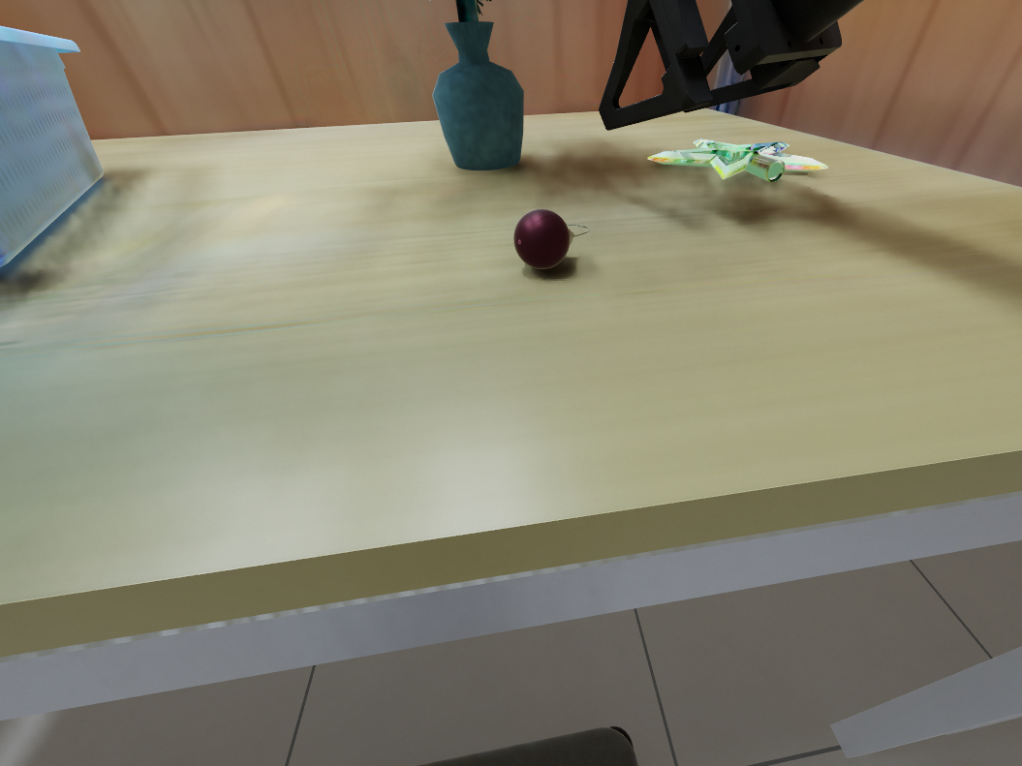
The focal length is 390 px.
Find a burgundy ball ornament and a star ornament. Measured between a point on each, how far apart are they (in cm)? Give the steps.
Burgundy ball ornament: at (546, 230), depth ≈ 17.7 cm
Star ornament: at (723, 157), depth ≈ 33.4 cm
Offset in the image plane ≈ 19.2 cm
Depth offset = 33.4 − 17.7 = 15.7 cm
Total distance = √(offset in the image plane² + depth offset²) = √(19.2² + 15.7²) = 24.8 cm
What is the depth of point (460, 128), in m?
0.332
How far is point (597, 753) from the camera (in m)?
0.469
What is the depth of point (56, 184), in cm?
28.1
